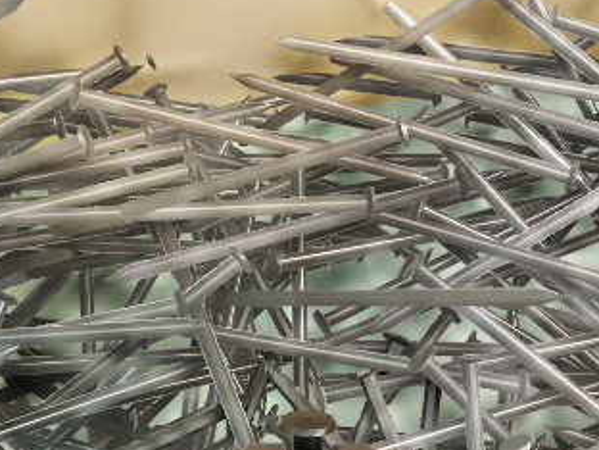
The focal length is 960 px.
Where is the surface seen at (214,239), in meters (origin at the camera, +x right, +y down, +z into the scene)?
(-0.018, 0.003, 0.201)

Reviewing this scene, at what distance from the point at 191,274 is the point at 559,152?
8.2cm

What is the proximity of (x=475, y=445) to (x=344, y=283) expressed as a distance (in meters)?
0.048

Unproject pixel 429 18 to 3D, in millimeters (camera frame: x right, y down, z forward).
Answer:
(27, -43, 205)

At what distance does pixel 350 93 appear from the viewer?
222 mm

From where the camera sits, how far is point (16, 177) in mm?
188

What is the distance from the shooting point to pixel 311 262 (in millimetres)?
190

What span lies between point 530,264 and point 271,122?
2.53 inches

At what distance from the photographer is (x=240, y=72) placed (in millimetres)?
210

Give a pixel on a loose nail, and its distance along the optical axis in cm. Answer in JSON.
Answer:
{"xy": [156, 264], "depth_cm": 18.1}

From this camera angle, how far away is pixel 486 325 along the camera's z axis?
186 mm

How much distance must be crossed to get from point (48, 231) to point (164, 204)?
2.3 centimetres

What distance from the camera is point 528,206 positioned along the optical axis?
0.701ft

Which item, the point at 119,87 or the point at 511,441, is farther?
the point at 119,87

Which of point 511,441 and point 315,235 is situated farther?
point 315,235

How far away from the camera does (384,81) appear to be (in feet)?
0.715

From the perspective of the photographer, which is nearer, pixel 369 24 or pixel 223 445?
pixel 223 445

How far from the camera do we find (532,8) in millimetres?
215
